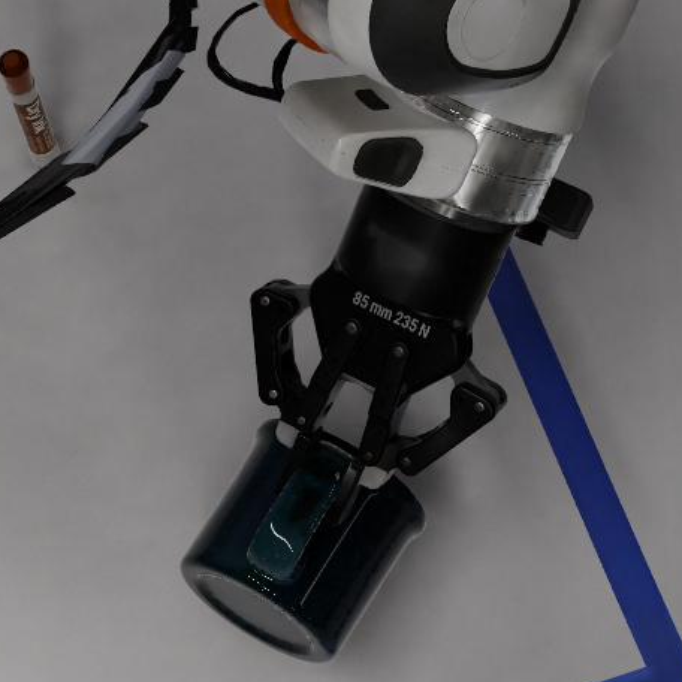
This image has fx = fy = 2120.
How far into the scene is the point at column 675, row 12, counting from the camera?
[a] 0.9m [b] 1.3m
[b]
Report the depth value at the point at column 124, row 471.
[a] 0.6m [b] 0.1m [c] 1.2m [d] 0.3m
[c]
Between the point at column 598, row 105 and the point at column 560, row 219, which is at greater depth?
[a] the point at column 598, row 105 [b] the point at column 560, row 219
[a]
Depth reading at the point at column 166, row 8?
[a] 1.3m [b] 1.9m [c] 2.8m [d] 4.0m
[a]
